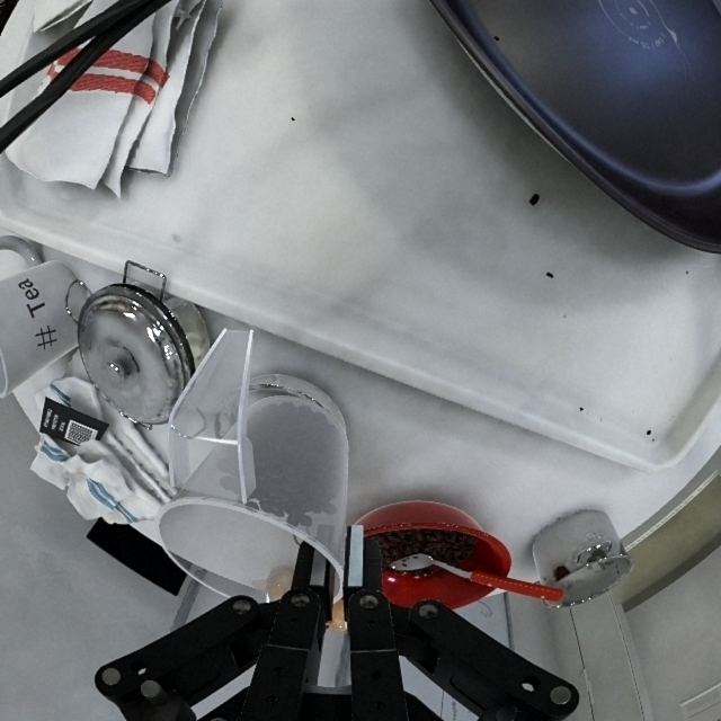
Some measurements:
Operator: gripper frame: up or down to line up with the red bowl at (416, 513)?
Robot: down
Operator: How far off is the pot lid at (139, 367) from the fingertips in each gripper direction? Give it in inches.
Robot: left: 5.0 in / up: 2.3 in / forward: 2.5 in
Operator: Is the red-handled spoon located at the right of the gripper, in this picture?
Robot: yes
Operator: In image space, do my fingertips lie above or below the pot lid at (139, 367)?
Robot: below
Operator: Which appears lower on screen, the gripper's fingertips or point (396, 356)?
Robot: the gripper's fingertips
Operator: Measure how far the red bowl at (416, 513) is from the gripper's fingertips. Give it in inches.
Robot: around 4.9 in
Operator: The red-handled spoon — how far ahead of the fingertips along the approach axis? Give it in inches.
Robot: around 2.5 in
